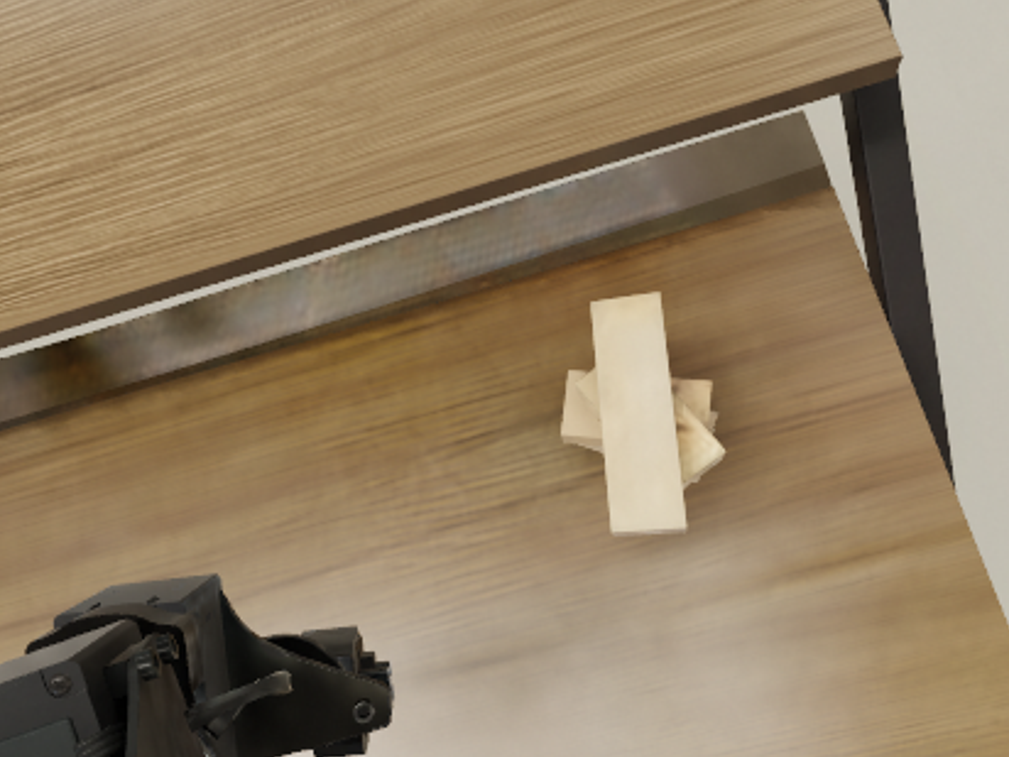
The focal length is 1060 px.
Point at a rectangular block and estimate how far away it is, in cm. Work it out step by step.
Pixel: (630, 422)
Endpoints: (623, 296), (649, 534)
Size in pixels = √((649 − 623)² + (534 − 296)²) = 239 px
True size ≈ 9.6 cm
Distance from the camera = focal length × true size / size in pixels = 1060 × 9.6 / 239 = 42.6 cm
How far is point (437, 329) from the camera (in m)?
0.540
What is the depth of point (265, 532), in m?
0.527
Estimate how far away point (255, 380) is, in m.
0.552
